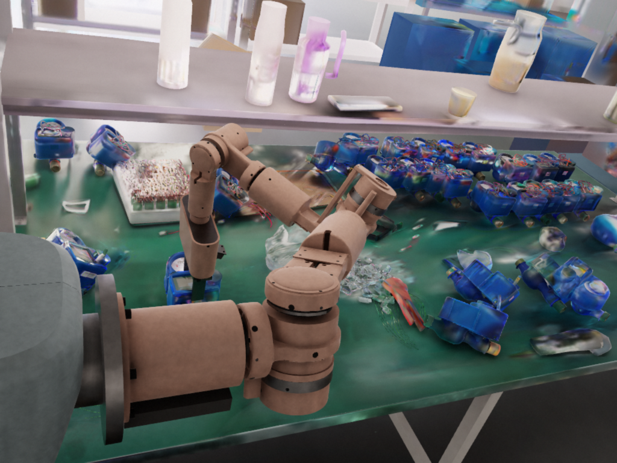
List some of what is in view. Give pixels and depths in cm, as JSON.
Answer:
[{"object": "blue meter", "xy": [55, 148], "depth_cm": 164.7}, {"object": "violet bottle", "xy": [316, 61], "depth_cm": 119.3}, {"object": "white bottle", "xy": [256, 83], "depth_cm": 115.5}]

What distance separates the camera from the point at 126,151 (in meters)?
1.717

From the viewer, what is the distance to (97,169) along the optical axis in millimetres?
1686

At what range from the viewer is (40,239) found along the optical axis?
1.746 ft

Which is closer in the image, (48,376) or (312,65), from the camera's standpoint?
(48,376)

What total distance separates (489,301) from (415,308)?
0.220 meters

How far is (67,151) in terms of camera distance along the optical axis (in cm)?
167.0

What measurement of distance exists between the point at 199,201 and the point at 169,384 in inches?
20.24

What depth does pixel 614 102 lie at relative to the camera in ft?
5.270

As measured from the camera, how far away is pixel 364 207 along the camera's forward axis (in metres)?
0.885

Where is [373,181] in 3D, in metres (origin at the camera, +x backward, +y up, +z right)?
(-0.904, 0.081, 0.107)

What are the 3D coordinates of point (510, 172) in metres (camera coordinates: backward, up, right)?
(-2.162, 0.230, 0.791)

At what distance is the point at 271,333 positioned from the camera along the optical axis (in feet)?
1.918

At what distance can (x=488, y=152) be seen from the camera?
2.216 metres

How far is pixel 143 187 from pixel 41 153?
1.111ft

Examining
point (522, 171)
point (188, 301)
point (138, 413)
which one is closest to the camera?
point (138, 413)

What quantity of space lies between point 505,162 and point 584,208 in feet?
1.109

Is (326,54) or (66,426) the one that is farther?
(326,54)
